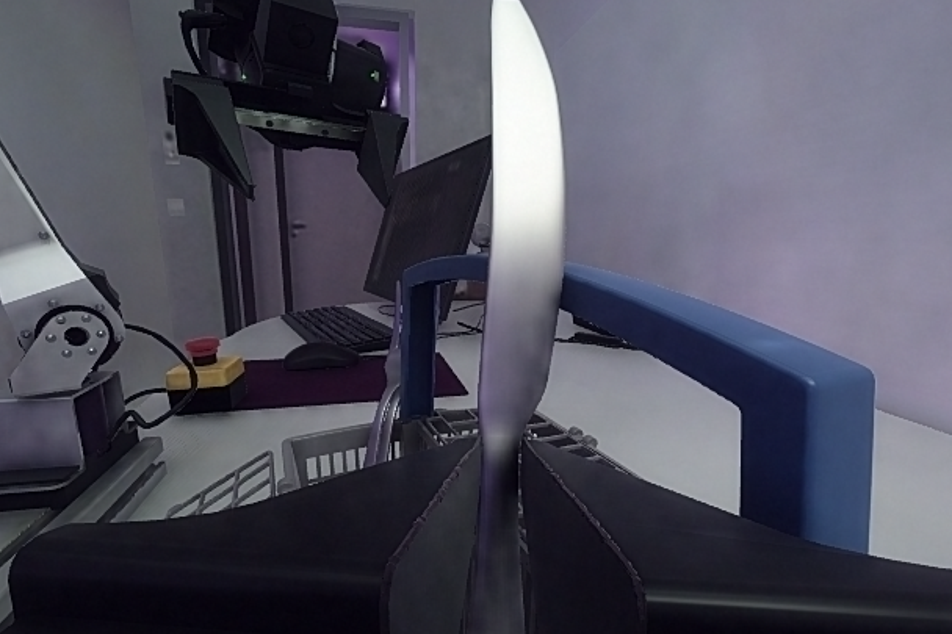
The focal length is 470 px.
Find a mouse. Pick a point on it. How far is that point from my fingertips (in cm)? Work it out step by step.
Where the fingertips would meet: pixel (500, 457), depth ~ 11.3 cm
Mouse: pixel (293, 360), depth ~ 76.2 cm
Ahead = object depth - fingertip depth = 76.2 - 11.3 = 64.9 cm
Right of the fingertips ~ -28.9 cm
Down from the fingertips ~ 0.2 cm
Total distance = sqrt(ahead**2 + right**2 + down**2) = sqrt(64.9**2 + (-28.9)**2 + 0.2**2) = 71.0 cm
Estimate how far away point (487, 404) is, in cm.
11.2
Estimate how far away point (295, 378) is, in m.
0.738
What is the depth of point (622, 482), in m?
0.066
